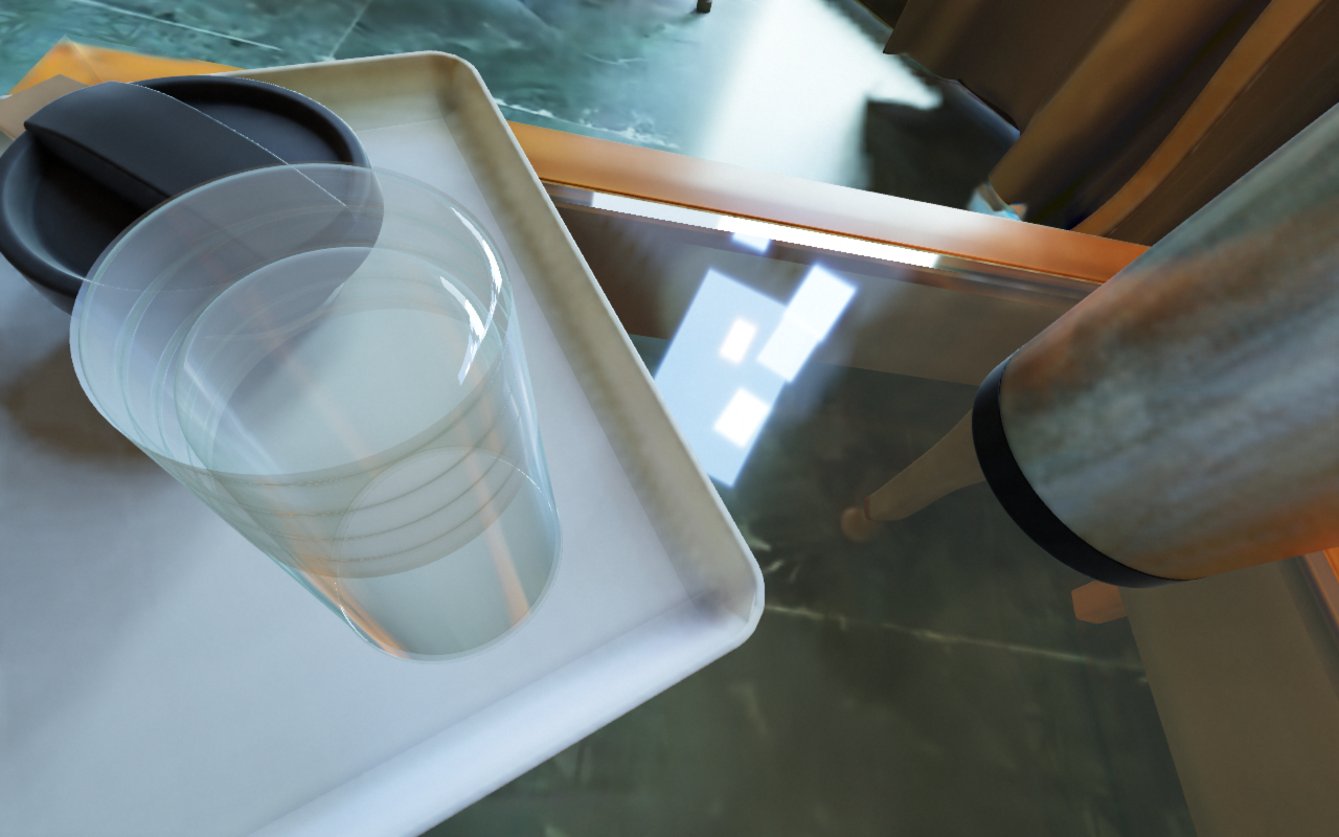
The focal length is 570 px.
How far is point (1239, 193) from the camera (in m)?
0.16
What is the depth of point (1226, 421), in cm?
15.3
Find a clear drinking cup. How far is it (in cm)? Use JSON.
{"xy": [340, 437], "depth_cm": 6.4}
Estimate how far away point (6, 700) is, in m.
0.14
